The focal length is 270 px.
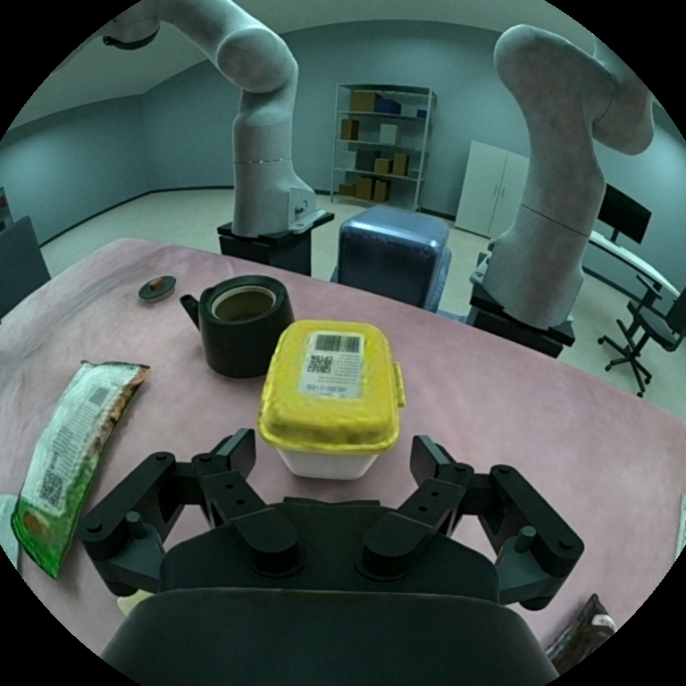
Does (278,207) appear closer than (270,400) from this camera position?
No

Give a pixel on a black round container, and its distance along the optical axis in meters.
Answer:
(246, 305), 0.283 meters

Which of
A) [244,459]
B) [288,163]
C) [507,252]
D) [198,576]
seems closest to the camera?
[198,576]

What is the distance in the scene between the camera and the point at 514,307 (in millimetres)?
315

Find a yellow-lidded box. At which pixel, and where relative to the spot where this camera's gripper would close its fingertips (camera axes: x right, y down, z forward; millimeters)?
(330,373), offset (-1, -41, -4)

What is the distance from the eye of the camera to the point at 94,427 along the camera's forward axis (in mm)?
145

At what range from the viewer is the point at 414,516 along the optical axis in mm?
60

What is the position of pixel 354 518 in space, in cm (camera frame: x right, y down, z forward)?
(0.3, 5.1, 6.8)

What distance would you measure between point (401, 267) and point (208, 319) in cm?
38.2

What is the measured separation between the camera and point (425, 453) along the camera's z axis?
0.116 meters

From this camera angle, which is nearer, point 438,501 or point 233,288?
point 438,501

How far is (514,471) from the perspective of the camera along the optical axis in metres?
0.087

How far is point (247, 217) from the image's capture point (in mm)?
445

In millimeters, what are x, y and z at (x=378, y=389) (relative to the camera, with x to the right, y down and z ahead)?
(18, 23, 134)

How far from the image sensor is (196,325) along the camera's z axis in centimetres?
23.7

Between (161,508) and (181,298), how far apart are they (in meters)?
0.209

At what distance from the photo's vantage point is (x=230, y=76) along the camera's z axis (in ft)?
0.781

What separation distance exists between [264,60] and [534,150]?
0.377 metres

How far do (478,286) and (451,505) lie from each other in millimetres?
364
